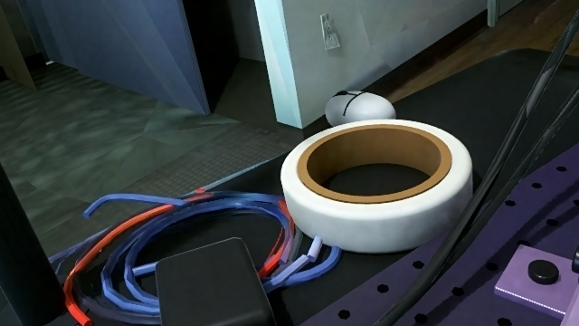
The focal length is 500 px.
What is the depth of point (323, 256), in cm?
30.0
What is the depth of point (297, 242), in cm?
31.1
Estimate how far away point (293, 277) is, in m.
0.282
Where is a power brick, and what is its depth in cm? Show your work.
Position in the image: (202, 311)
Edge pixels: (161, 324), (264, 290)
Size in the image = sqrt((264 - 161)^2 + (324 - 290)^2) = 108 px
True size ≈ 5.1 cm
Depth = focal length * true size / size in the image = 500 * 5.1 / 108 = 23.6 cm
